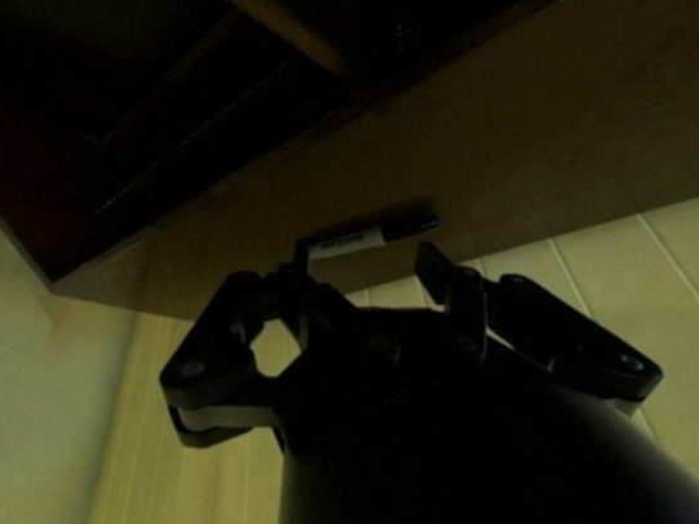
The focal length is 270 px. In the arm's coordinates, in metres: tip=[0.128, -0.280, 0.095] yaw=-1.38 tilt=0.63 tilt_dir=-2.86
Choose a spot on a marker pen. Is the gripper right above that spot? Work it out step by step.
Marker pen: pixel (346, 246)
Where the gripper would land: (349, 178)
Error right in the image ≈ 0.006 m
Error up in the image ≈ -0.074 m
Image right, in the arm's axes = (cos(yaw), sin(yaw)) = (cos(-1.38), sin(-1.38)) = (0.190, -0.982)
Image up, in the arm's axes = (-sin(yaw), cos(yaw)) = (0.982, 0.190)
Move = error right × image right + error up × image up = 0.006 × (0.190, -0.982) + (-0.074) × (0.982, 0.190) = (-0.072, -0.020) m
Goal = tip + move = (0.128, -0.280) + (-0.072, -0.020) = (0.056, -0.300) m
Length of the move = √((-0.072)² + (-0.020)²) = 0.075 m
Lined up (within 0.02 m)? 0.075 ≥ 0.02, so no
